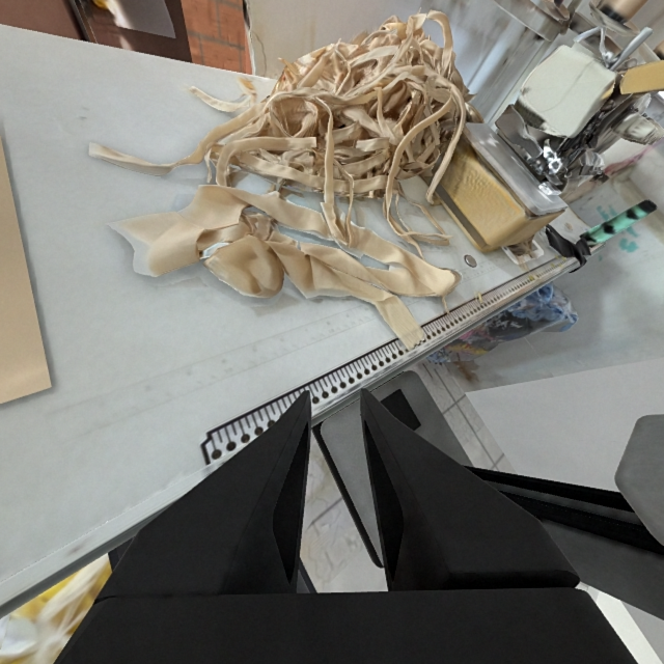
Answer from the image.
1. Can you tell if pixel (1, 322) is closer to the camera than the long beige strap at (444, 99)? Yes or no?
Yes.
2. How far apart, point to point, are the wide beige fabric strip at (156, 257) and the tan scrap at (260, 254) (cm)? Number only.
8.0
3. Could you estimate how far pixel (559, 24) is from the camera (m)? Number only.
0.492
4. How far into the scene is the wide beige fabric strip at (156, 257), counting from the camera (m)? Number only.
0.173
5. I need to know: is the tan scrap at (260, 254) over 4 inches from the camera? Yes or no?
Yes.
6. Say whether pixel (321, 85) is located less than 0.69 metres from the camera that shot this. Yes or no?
Yes.
